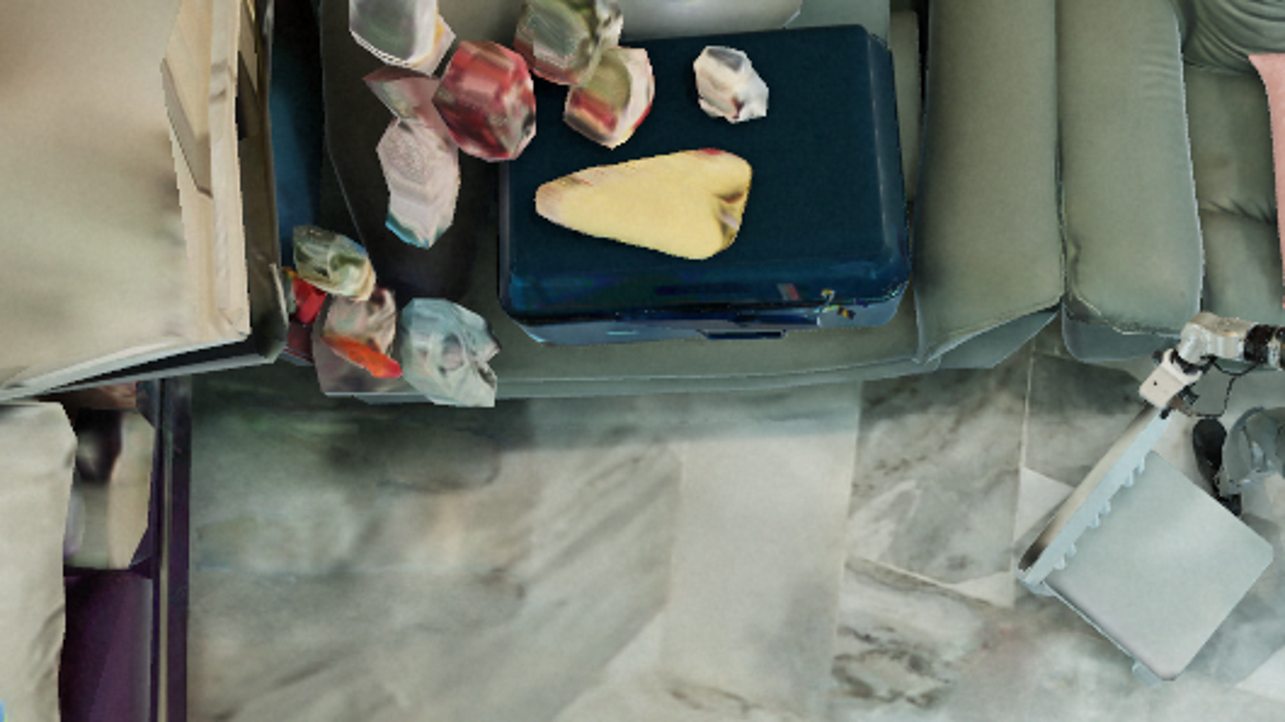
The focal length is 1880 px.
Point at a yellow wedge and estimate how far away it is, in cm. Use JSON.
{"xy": [638, 199], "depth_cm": 286.4}
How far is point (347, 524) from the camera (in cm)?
356.9
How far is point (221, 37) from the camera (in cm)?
288.0
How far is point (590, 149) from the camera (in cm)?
293.4
